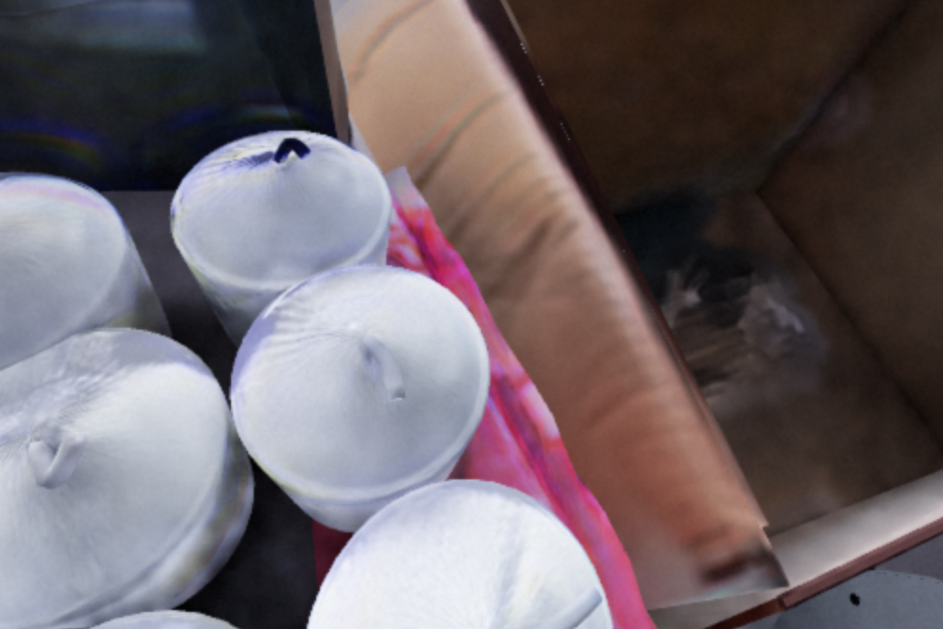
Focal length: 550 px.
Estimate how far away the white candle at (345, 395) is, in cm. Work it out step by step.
Real span ≈ 3.8 cm
Edges: (250, 452), (474, 320)
Span in the image = sqrt((474 - 250)^2 + (452 - 320)^2) = 260 px
Depth = focal length * real span / span in the image = 550 * 3.8 / 260 = 8.0 cm
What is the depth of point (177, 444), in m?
0.075
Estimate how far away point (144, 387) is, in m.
0.078
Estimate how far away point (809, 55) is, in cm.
46.5
